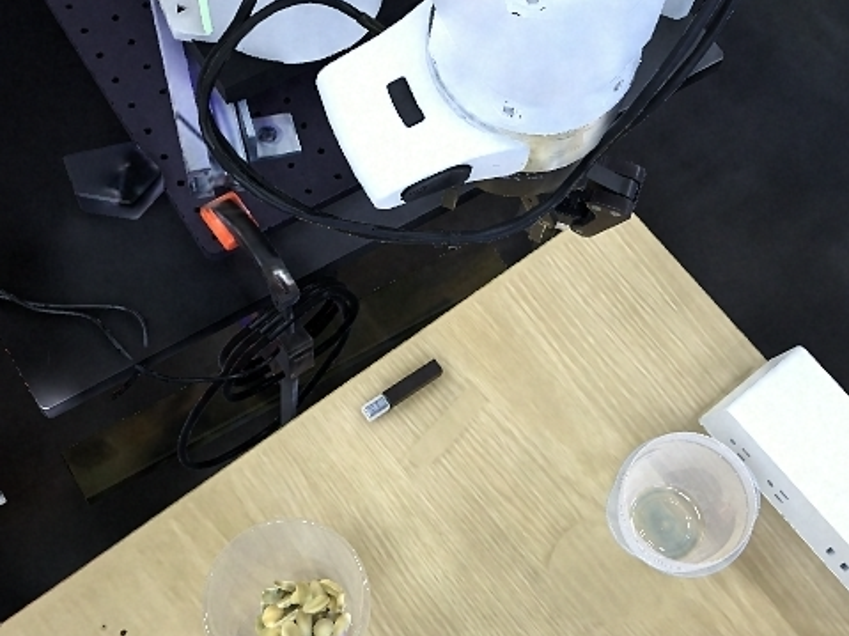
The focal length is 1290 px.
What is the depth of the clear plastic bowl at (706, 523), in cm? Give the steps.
Physical size ≈ 9.3 cm
Edge pixels: (618, 470), (749, 536)
Size in pixels = √((749 - 618)² + (536 - 470)²) = 147 px
Distance from the camera = focal length · physical size / size in pixels = 1290 · 9.3 / 147 = 81.6 cm
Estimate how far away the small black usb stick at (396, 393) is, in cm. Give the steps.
Physical size ≈ 6.1 cm
Edge pixels: (365, 415), (439, 365)
Size in pixels = √((439 - 365)² + (415 - 365)²) = 89 px
Distance from the camera = focal length · physical size / size in pixels = 1290 · 6.1 / 89 = 88.4 cm
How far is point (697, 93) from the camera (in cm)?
194.5
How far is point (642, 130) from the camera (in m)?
1.90
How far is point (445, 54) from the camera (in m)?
0.51
